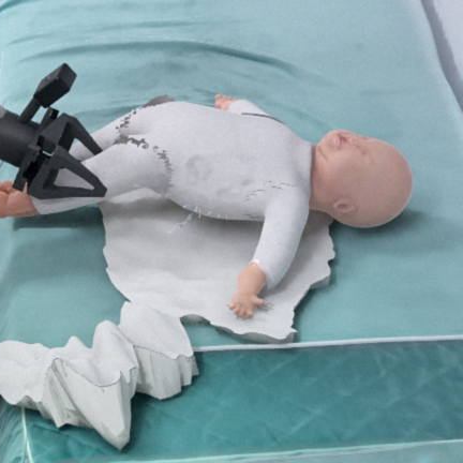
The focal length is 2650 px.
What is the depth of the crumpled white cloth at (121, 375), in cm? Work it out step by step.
True size: about 18.9 cm
Endpoints: (26, 407), (193, 352)
Size in the image = sqrt((193 - 26)^2 + (407 - 352)^2) = 176 px
Distance = focal length * true size / size in the image = 2650 * 18.9 / 176 = 284.6 cm
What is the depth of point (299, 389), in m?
2.798
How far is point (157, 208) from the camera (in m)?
3.134
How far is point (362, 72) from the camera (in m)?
3.455
